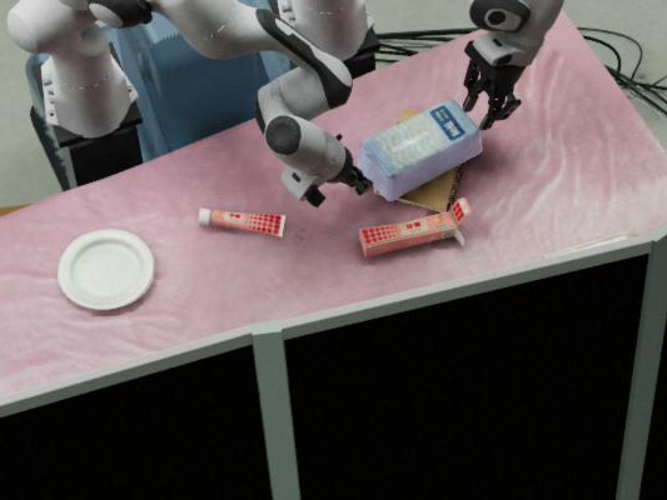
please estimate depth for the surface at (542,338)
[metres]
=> The distance between the lens and the surface at (542,338) is 3.44 m.
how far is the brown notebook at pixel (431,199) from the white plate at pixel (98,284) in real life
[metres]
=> In the real scene, the white plate at pixel (98,284) and the brown notebook at pixel (431,199) are separated by 0.65 m, point to point.
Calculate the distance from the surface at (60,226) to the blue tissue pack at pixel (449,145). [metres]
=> The distance of the surface at (60,226) from the blue tissue pack at pixel (449,145) is about 0.76 m.
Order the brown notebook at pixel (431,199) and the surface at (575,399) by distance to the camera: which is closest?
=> Looking at the brown notebook at pixel (431,199) and the surface at (575,399), the camera sits closer to the surface at (575,399).
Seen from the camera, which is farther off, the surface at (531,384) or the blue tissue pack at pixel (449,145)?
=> For the surface at (531,384) versus the blue tissue pack at pixel (449,145), the deeper object is the blue tissue pack at pixel (449,145).
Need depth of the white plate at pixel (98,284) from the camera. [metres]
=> From where the picture was taken, the white plate at pixel (98,284) is about 4.49 m away.
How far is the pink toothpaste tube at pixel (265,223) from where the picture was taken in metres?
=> Looking through the camera, the pink toothpaste tube at pixel (265,223) is about 4.54 m away.
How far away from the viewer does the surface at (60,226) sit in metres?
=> Along the camera's viewing axis, the surface at (60,226) is 4.57 m out.
